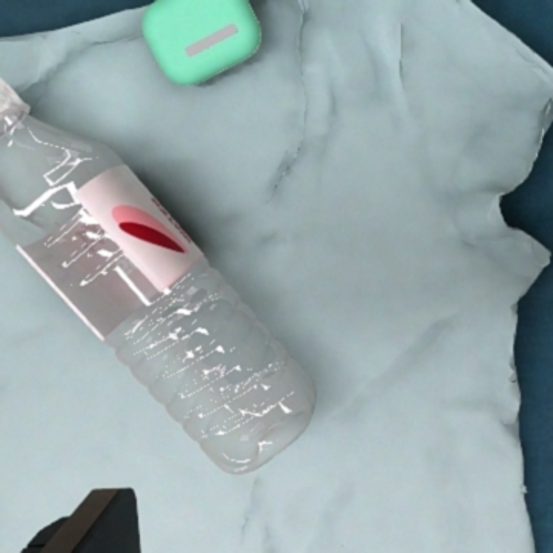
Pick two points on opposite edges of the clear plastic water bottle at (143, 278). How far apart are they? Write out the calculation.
Actual size ≈ 6.4 cm
Edge pixels: (90, 328), (188, 238)
Size in pixels = sqrt((188 - 90)^2 + (328 - 238)^2) = 133 px
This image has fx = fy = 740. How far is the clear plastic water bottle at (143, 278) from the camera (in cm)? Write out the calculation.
Distance from the camera = focal length * actual size / size in pixels = 740 * 6.4 / 133 = 35.6 cm
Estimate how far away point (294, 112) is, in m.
0.39
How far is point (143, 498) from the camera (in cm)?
44.1
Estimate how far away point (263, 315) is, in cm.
40.6
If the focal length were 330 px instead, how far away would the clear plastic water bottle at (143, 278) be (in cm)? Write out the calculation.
Distance from the camera = focal length * actual size / size in pixels = 330 * 6.4 / 133 = 15.9 cm
